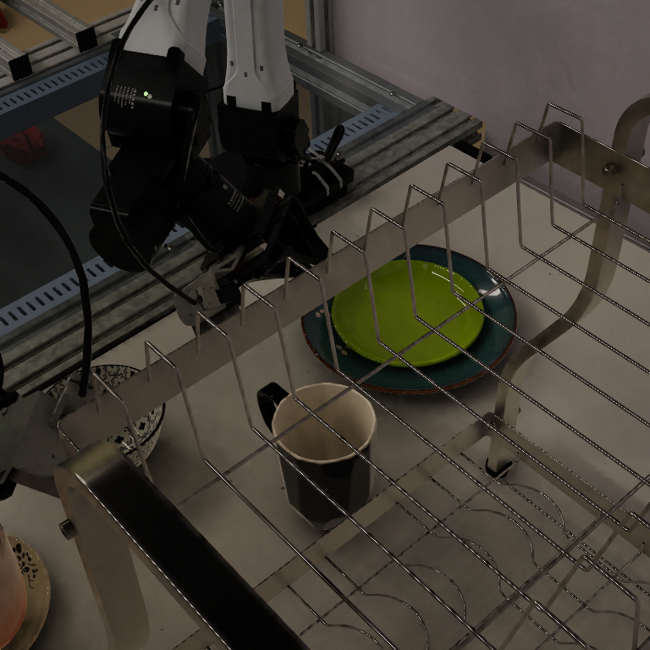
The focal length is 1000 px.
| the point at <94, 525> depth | 0.439 meters |
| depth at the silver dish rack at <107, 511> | 0.371 meters |
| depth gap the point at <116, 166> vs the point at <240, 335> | 0.316 meters |
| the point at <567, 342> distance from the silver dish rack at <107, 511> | 0.713 meters |
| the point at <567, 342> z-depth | 1.003 meters |
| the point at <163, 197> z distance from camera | 0.846 meters |
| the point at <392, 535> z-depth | 0.848 meters |
